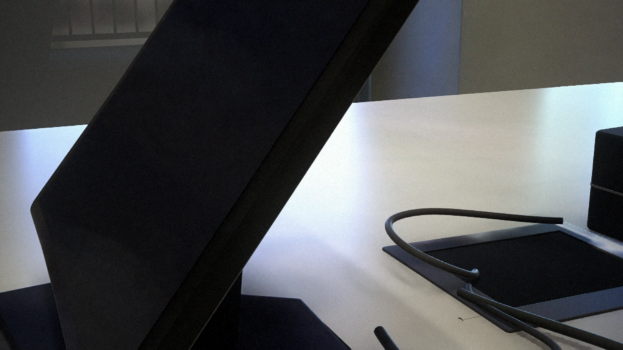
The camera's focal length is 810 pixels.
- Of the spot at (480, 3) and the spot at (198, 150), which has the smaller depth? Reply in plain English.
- The spot at (198, 150) is closer.
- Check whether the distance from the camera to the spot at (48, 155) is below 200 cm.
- yes
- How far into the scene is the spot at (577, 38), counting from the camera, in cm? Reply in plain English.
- Maybe 253.9 cm.
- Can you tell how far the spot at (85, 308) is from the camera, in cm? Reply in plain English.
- It's about 32.5 cm away.
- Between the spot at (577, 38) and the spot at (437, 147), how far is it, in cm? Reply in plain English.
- It's about 188.9 cm.
